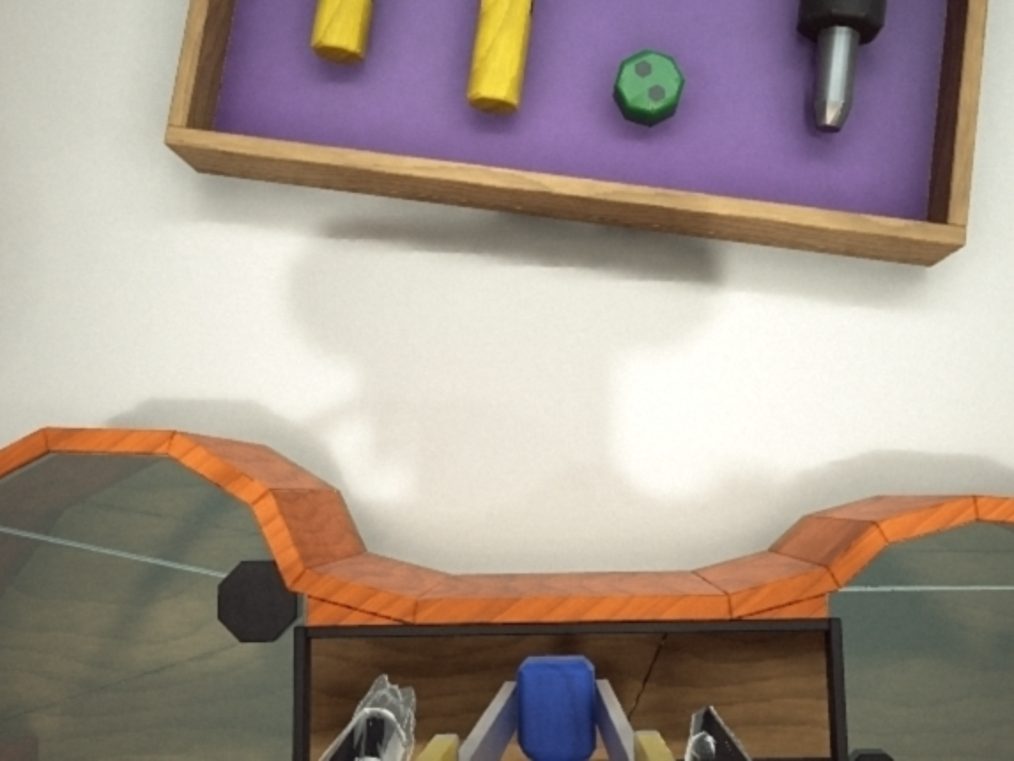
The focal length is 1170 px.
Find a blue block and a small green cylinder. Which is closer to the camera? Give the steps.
Blue block: pixel (542, 731), depth ~ 16.1 cm
Small green cylinder: pixel (650, 89), depth ~ 24.6 cm
Comparison: 16.1 < 24.6
Answer: blue block
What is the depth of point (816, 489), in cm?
24.9
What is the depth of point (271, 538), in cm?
19.0
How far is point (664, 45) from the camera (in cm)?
25.6
